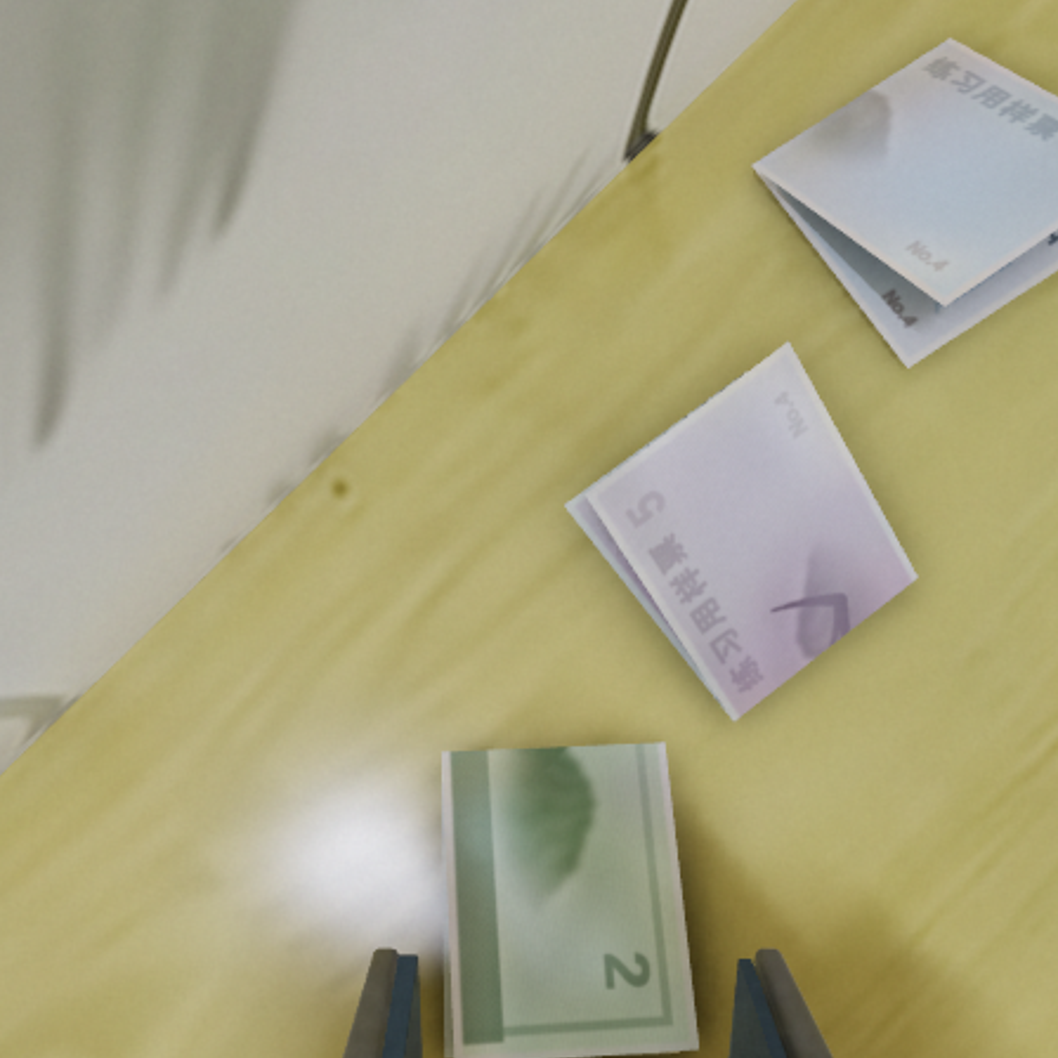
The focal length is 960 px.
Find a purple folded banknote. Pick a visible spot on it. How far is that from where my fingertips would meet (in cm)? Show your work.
Where the fingertips would meet: pixel (575, 1008), depth ≈ 15.2 cm
Purple folded banknote: pixel (771, 513), depth ≈ 22.2 cm
Ahead = object depth - fingertip depth = 22.2 - 15.2 = 7.0 cm
Right of the fingertips ≈ 5.0 cm
Down from the fingertips ≈ -8.7 cm
Straight-line distance = sqrt(ahead^2 + right^2 + down^2) = sqrt(7.0^2 + 5.0^2 + (-8.7)^2) = 12.2 cm
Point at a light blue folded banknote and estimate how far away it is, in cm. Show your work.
Location: (938, 145)
Edges: (898, 70), (1037, 283)
Size in pixels = sqrt((1037 - 898)^2 + (283 - 70)^2) = 254 px
Physical size ≈ 6.8 cm
Depth = focal length * physical size / size in pixels = 960 * 6.8 / 254 = 25.7 cm
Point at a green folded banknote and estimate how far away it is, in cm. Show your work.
Location: (549, 856)
Edges: (557, 746), (572, 1057)
Size in pixels = sqrt((572 - 557)^2 + (1057 - 746)^2) = 311 px
Physical size ≈ 6.8 cm
Depth = focal length * physical size / size in pixels = 960 * 6.8 / 311 = 21.0 cm
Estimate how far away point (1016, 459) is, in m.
0.241
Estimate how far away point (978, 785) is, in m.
0.229
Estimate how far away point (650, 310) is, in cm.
24.8
